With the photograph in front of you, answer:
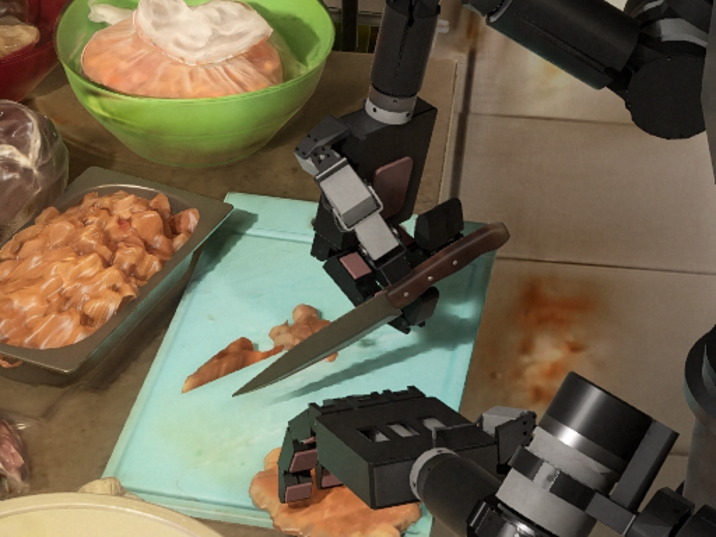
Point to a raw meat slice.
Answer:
[211, 369]

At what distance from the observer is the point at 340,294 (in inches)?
81.53

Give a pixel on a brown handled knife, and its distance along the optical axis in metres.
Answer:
[491, 239], 1.858 metres

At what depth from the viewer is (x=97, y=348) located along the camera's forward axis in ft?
6.23

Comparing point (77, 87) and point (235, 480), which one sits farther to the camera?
point (77, 87)

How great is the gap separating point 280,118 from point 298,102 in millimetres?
28

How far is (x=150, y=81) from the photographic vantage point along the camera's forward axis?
2163mm

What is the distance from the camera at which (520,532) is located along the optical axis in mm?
1350

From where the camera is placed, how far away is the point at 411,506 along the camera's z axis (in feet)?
5.85

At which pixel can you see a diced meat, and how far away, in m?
(148, 231), 2.030 m

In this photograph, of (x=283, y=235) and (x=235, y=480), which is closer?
(x=235, y=480)

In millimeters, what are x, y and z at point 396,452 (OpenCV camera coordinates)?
(29, 141, 1524)

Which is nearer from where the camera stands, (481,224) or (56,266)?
(56,266)

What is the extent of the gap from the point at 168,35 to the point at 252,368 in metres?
0.40

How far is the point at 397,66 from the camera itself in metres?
1.83

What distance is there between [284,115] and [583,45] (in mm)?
479

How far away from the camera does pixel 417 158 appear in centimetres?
193.9

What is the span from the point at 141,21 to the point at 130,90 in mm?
79

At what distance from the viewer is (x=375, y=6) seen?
3390mm

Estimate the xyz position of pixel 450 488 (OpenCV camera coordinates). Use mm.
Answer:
(67, 160, 1445)

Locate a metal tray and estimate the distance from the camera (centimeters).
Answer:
(55, 369), 186.7 centimeters
